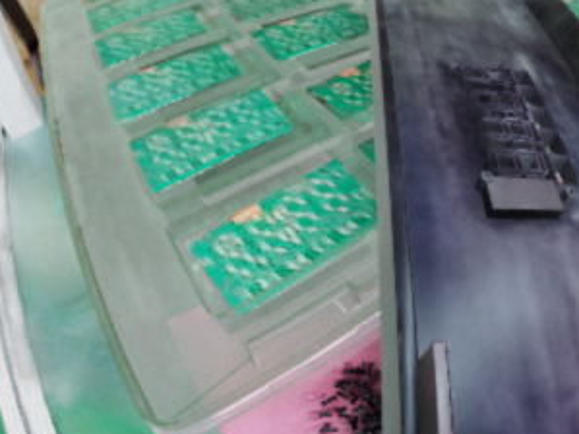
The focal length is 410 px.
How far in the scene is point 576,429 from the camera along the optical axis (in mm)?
87

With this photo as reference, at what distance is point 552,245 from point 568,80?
0.118 meters

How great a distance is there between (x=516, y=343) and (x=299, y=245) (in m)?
0.112

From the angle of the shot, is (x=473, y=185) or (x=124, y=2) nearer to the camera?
(x=473, y=185)

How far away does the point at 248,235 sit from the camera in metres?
0.199

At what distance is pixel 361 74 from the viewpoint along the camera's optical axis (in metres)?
0.265

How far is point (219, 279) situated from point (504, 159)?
0.132m

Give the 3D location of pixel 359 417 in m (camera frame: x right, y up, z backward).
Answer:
(0.034, -0.109, -0.203)

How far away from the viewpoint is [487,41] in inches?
7.84

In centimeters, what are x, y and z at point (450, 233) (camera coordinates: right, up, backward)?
(5.3, -0.6, -12.9)

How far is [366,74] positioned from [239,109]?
9.2cm

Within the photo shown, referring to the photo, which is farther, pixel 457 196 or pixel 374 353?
pixel 374 353

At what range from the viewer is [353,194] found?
0.688 feet

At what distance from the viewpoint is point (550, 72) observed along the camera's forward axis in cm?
18.2

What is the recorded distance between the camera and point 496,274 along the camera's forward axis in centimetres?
11.9

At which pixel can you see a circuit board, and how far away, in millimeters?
(274,243), 196 millimeters

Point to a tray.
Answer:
(126,252)

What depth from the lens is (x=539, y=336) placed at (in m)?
0.105

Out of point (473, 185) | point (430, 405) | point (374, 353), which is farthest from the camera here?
point (374, 353)
